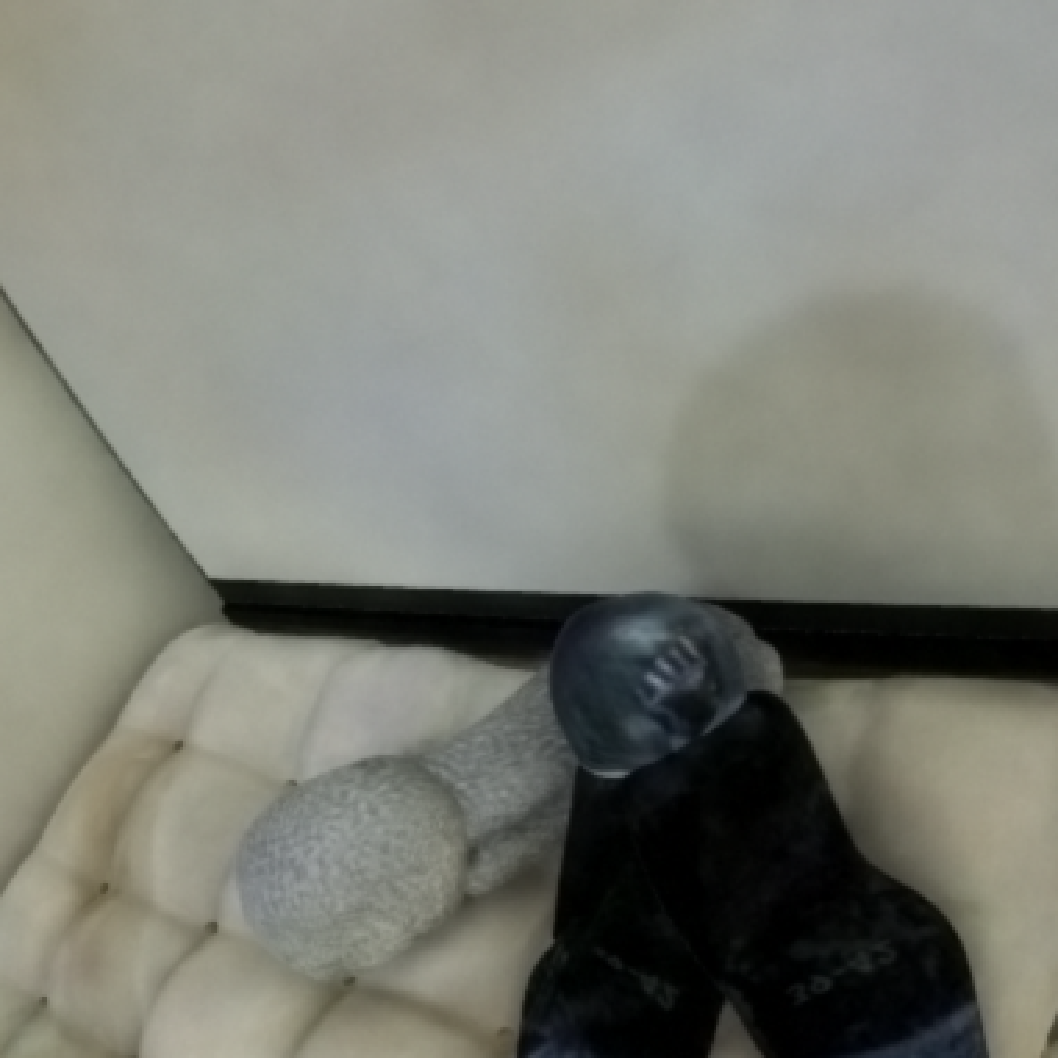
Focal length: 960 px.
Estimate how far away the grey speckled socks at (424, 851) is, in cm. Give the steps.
Real span ≈ 5.2 cm
Edge pixels: (378, 755), (453, 913)
Span in pixels = √((453 − 378)² + (913 − 755)²) = 175 px
Distance from the camera = focal length × real span ÷ span in pixels = 960 × 5.2 ÷ 175 = 28.5 cm
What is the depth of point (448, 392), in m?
0.298
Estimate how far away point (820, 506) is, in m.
0.277
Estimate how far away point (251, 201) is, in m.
0.265
